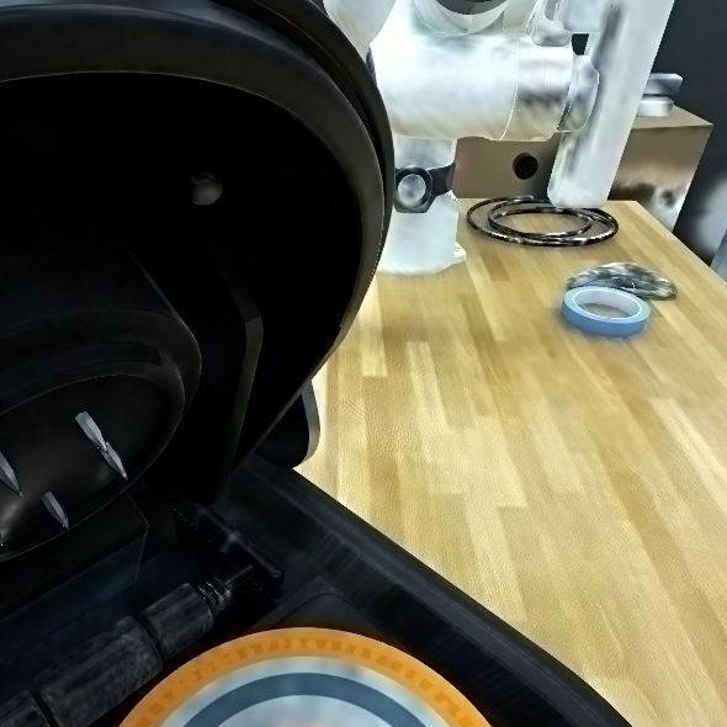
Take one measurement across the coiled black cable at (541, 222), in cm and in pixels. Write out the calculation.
Real span ≈ 23.4 cm
Edges: (468, 210), (614, 234)
Span in pixels = sqrt((614 - 468)^2 + (234 - 210)^2) = 148 px
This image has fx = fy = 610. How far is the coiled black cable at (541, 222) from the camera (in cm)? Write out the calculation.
Depth = focal length * real span / span in pixels = 610 * 23.4 / 148 = 96.4 cm
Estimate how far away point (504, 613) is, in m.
0.437
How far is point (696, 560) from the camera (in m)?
0.473
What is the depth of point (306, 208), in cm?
8.5
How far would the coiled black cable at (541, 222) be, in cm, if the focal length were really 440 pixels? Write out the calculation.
Depth = focal length * real span / span in pixels = 440 * 23.4 / 148 = 69.6 cm
